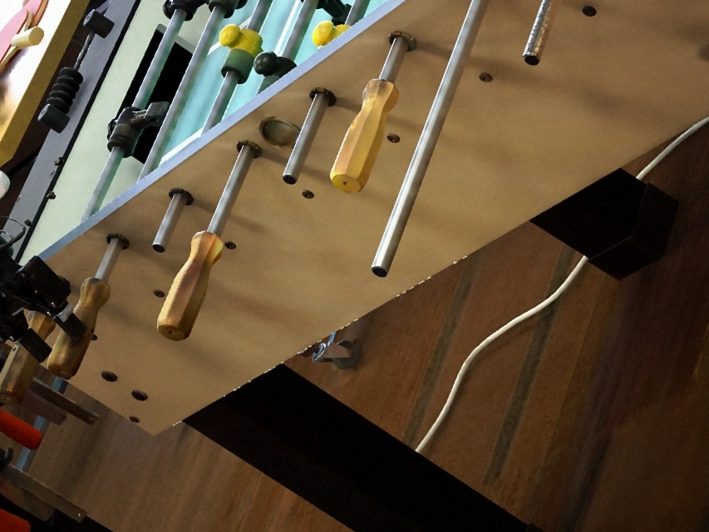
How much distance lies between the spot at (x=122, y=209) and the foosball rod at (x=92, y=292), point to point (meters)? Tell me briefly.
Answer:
I'd say 0.10 m.
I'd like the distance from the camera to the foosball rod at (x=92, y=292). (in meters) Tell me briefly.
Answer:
Close to 3.19 m.
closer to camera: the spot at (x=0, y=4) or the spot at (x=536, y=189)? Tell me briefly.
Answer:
The spot at (x=536, y=189) is closer to the camera.
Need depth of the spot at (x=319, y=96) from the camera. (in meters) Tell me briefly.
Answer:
2.89 m, roughly.
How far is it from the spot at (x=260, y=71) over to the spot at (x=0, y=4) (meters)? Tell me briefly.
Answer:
Approximately 2.01 m.
